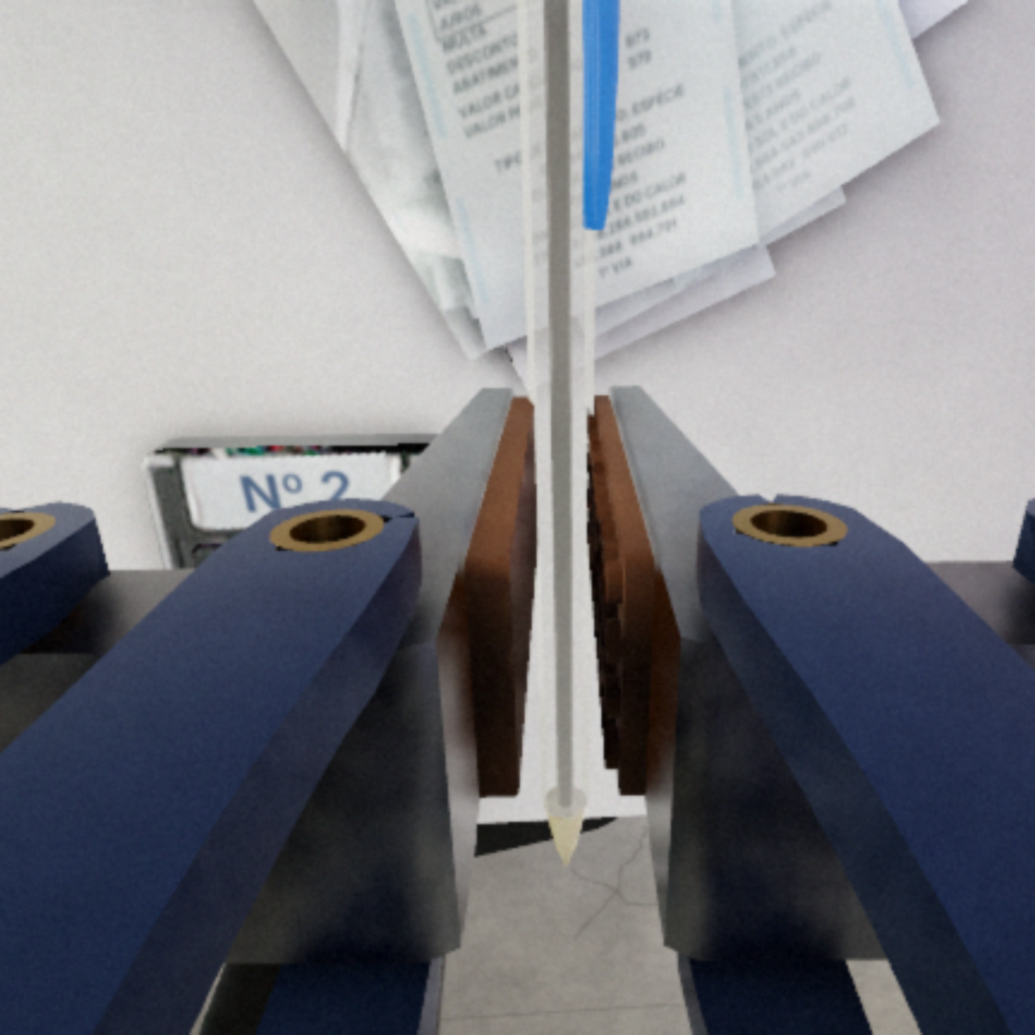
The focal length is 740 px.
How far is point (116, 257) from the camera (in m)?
0.212
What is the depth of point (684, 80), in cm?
18.7
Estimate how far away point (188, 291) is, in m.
0.217
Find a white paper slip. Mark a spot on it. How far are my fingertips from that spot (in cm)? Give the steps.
Where the fingertips would meet: pixel (561, 471), depth ≈ 10.0 cm
White paper slip: pixel (801, 140), depth ≈ 19.6 cm
Ahead = object depth − fingertip depth = 19.6 − 10.0 = 9.6 cm
Right of the fingertips ≈ 6.3 cm
Down from the fingertips ≈ -9.4 cm
Straight-line distance = √(ahead² + right² + down²) = √(9.6² + 6.3² + (-9.4)²) = 14.8 cm
